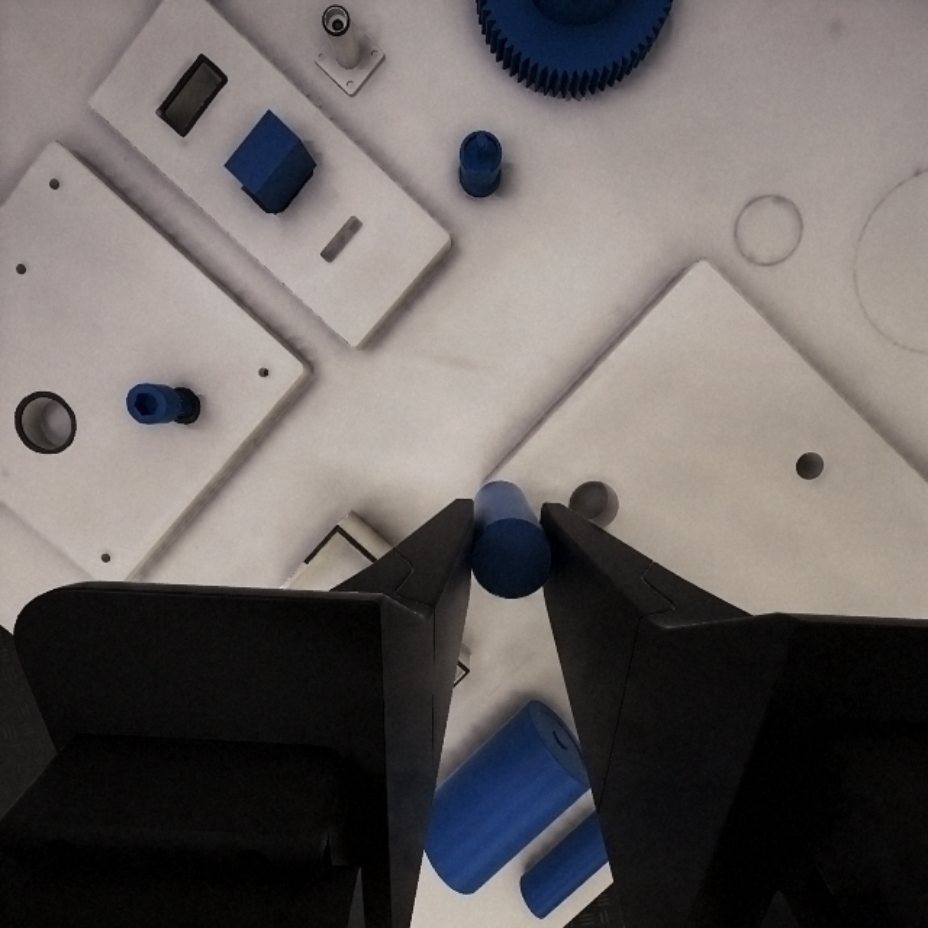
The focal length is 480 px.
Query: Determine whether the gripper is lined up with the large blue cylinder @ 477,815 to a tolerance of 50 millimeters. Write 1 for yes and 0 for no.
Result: 0
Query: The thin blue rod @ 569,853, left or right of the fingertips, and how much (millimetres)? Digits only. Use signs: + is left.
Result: -31
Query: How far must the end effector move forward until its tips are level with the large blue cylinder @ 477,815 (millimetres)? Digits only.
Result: 6
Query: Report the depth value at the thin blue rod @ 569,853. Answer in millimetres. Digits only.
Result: 181
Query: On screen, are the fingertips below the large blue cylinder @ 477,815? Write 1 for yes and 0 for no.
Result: 0
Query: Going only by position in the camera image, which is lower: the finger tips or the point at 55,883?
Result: the point at 55,883
